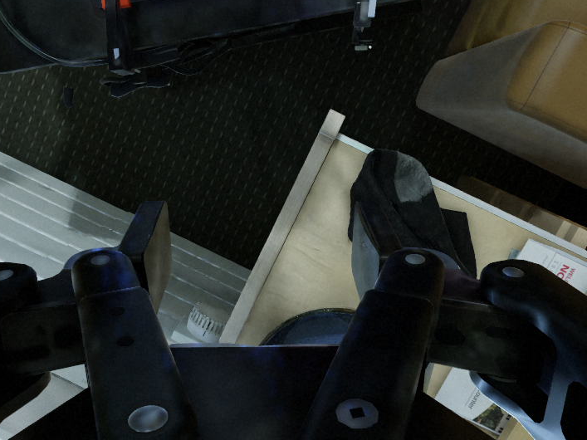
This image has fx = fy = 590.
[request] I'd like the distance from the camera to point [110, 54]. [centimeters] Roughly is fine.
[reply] 57 cm
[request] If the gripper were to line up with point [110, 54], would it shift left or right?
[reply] left
